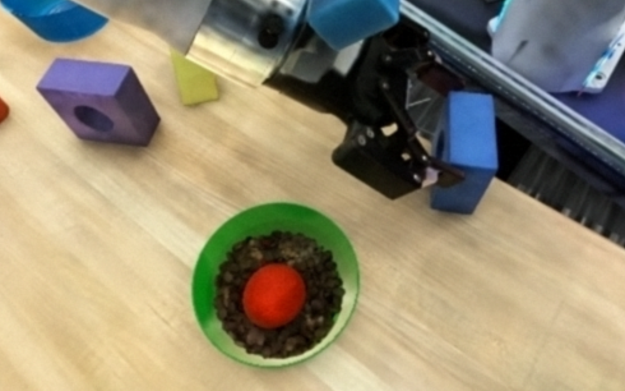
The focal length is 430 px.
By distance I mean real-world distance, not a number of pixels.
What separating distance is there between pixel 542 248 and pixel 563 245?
0.02 meters

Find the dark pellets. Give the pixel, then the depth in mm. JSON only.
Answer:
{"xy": [276, 346], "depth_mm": 317}

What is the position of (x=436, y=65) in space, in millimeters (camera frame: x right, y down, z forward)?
(103, -108, 337)

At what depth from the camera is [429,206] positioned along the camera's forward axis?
0.39 meters

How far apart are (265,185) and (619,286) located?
1.017 feet

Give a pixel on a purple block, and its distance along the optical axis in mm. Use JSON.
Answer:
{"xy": [97, 95], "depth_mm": 368}

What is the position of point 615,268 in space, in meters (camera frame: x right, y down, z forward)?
(0.252, 0.058, 0.351)

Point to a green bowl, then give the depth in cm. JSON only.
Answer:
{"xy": [288, 216], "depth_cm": 34.9}

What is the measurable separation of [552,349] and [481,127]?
176 millimetres

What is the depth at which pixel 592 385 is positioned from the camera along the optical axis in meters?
0.31

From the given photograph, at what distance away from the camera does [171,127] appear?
1.458 ft

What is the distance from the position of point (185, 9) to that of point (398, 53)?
15.6 cm

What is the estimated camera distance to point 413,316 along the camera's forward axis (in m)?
0.34

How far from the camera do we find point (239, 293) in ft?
1.10

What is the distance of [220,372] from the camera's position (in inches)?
13.00

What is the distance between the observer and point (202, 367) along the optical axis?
0.33 metres

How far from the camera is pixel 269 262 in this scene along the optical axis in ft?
1.15
